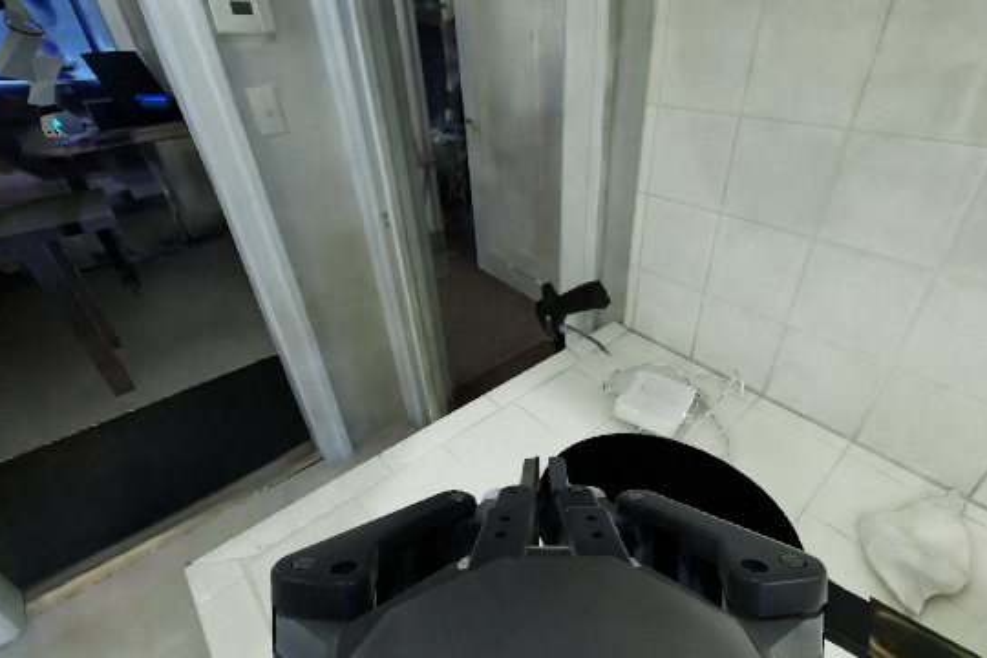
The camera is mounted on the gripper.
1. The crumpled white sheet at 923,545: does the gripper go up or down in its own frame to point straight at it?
Shift down.
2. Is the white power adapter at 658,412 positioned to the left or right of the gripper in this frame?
That's right.
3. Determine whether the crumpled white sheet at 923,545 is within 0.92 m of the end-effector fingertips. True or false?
True
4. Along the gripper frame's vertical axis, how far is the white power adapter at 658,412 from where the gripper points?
The gripper should go 0.051 m down.
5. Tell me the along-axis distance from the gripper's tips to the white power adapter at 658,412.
Something like 0.368 m.
